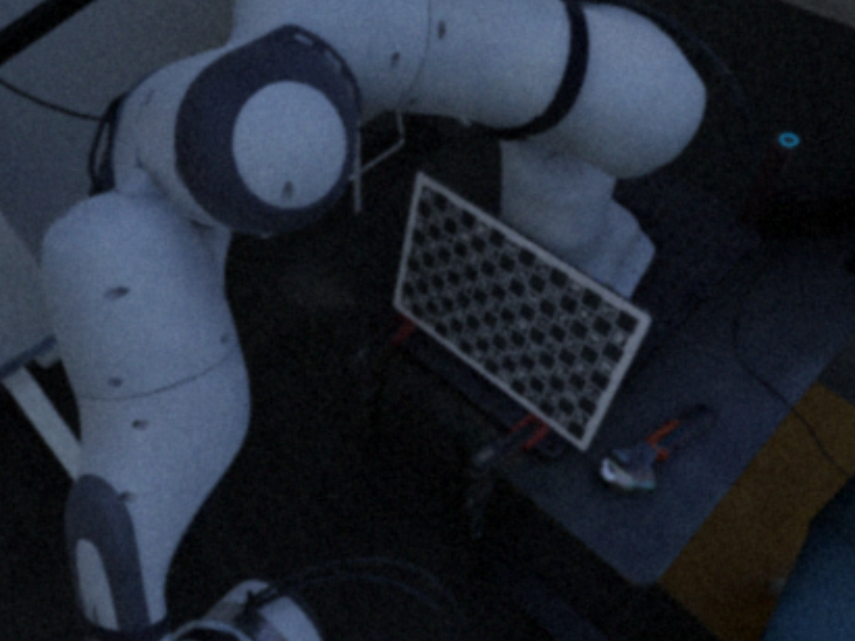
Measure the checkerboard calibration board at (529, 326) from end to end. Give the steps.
True size ≈ 29.5 cm
Opposite edges: (403, 247), (619, 383)
Size in the image = sqrt((619 - 403)^2 + (383 - 247)^2) = 255 px
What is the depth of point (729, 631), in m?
1.419
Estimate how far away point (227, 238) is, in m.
0.488
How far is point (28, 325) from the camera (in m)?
1.340
